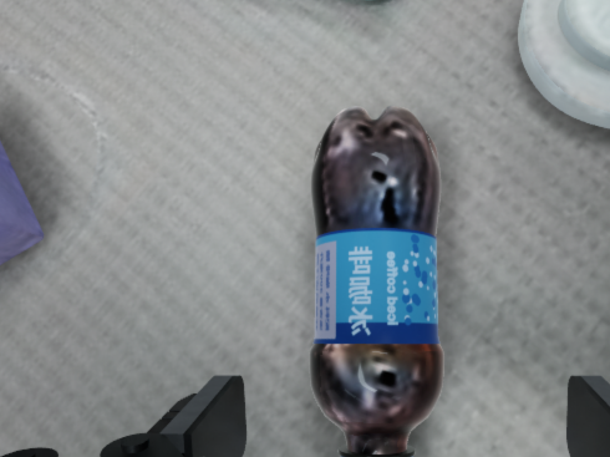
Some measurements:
**How far back from the lens is the spot at pixel (390, 323) in cm? Just the number.**
19.9

**What distance separates the spot at pixel (355, 435) from the camera in cm? Just the number.**
20.5

**How far from the camera would you say the spot at pixel (339, 263) is in cm? Just the number.**
21.0

**Quick one: depth of the spot at pixel (364, 369) in cm? Just the number.**
19.4

**Compare the depth of the spot at pixel (390, 145) and the spot at pixel (609, 442). Which is farther?**
spot at pixel (390, 145)

**Roughly how far is the spot at pixel (364, 369) from the spot at pixel (606, 13) in the actual scene in cm? Just the number.**
19.0

